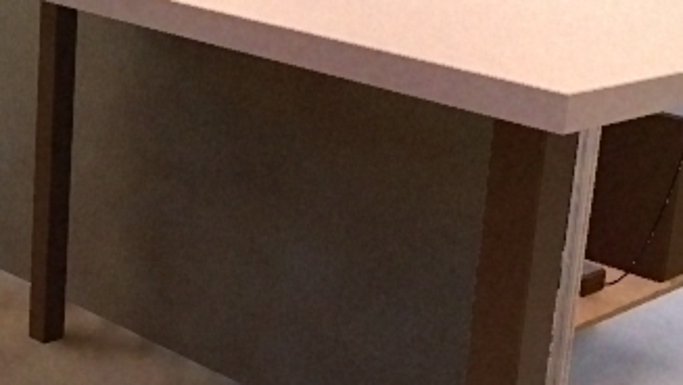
Nearer to camera: the point at (166, 139), or the point at (433, 254)?
=> the point at (433, 254)
Q: distance between the point at (433, 254) and the point at (55, 166), in cm? Round it. Write numbers in words.
=> sixty-two centimetres
Roughly how far is the point at (161, 335) from the point at (312, 337) in the actual scene, in cm? Round it. Write numbers in words.
=> thirty-two centimetres
Give me the depth of the point at (312, 337). Report lengths in cm. Round it. Write numbers in words.
=> two hundred centimetres
What distance is there between the point at (61, 109) and the point at (166, 139), in cm? Round it. Write numbers in words.
=> sixteen centimetres
From where this photo was taken, how far away is the point at (65, 383), in cm? Round it. Write numbers in words.
=> two hundred six centimetres
